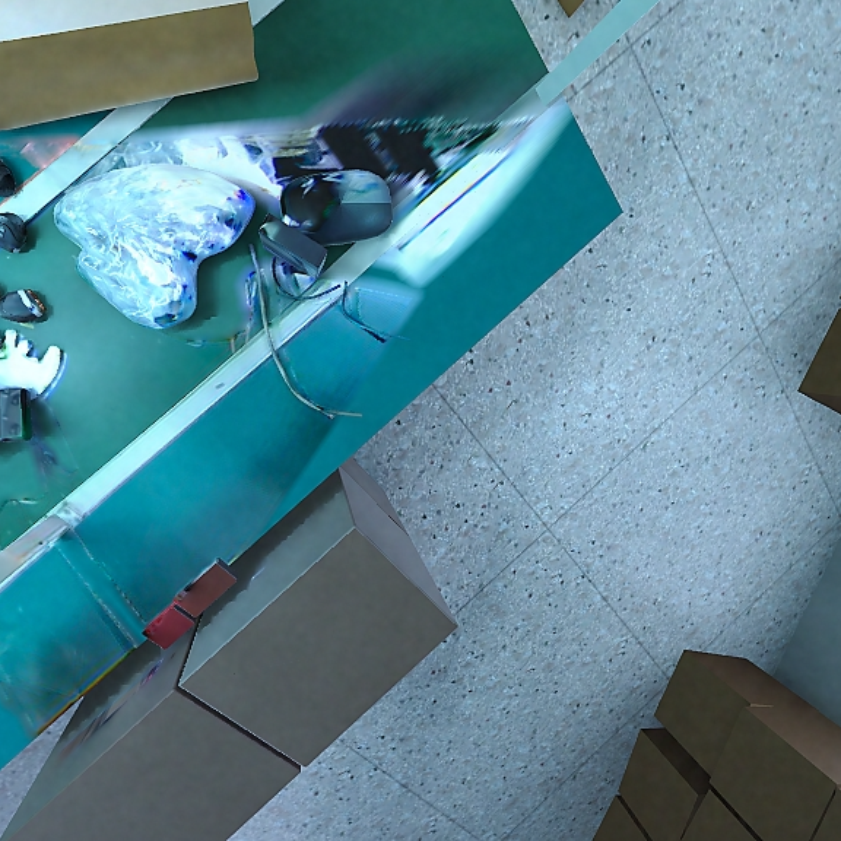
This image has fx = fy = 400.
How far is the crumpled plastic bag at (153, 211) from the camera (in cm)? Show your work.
Actual size ~ 27.9 cm
Edges: (102, 294), (182, 165)
Size in pixels = sqrt((182 - 102)**2 + (294 - 165)**2) = 152 px
Distance from the camera = focal length * actual size / size in pixels = 400 * 27.9 / 152 = 73.4 cm
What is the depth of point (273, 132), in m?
0.77
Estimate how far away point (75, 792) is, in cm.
81.2
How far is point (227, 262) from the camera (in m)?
0.80
